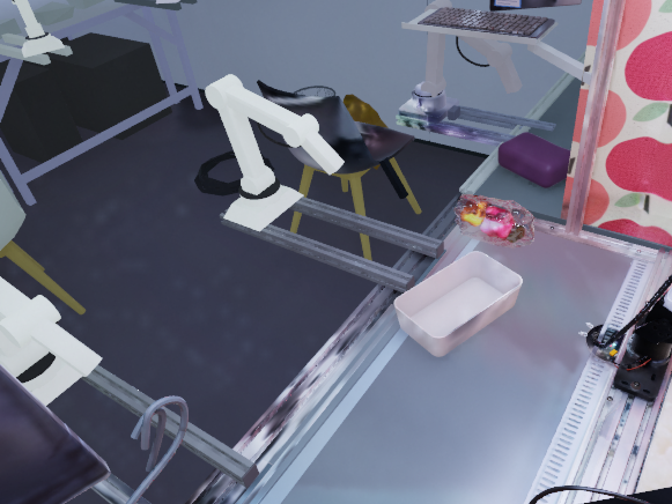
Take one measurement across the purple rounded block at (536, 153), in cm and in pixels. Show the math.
Physical size ≈ 11.9 cm
Edges: (525, 179), (543, 138)
Apparent size = √((543 - 525)² + (179 - 138)²) = 45 px
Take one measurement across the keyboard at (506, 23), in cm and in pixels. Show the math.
Physical size ≈ 29.0 cm
Edges: (430, 14), (548, 28)
Apparent size = √((548 - 430)² + (28 - 14)²) = 119 px
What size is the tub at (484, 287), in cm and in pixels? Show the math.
Physical size ≈ 24.0 cm
Edges: (408, 335), (505, 266)
Apparent size = √((505 - 408)² + (335 - 266)²) = 119 px
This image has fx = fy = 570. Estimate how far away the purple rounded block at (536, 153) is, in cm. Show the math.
Depth = focal length · physical size / apparent size = 570 · 11.9 / 45 = 150.7 cm
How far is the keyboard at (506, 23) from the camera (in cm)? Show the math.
Depth = focal length · physical size / apparent size = 570 · 29.0 / 119 = 138.9 cm
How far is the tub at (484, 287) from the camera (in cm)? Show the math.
Depth = focal length · physical size / apparent size = 570 · 24.0 / 119 = 115.0 cm
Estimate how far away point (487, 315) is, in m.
1.067
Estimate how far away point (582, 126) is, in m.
1.178
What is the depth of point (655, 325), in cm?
92.1
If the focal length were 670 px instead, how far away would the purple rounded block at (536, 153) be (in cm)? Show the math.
Depth = focal length · physical size / apparent size = 670 · 11.9 / 45 = 177.2 cm
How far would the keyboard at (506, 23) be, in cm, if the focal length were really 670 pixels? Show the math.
Depth = focal length · physical size / apparent size = 670 · 29.0 / 119 = 163.3 cm
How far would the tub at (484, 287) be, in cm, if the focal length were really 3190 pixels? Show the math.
Depth = focal length · physical size / apparent size = 3190 · 24.0 / 119 = 643.4 cm
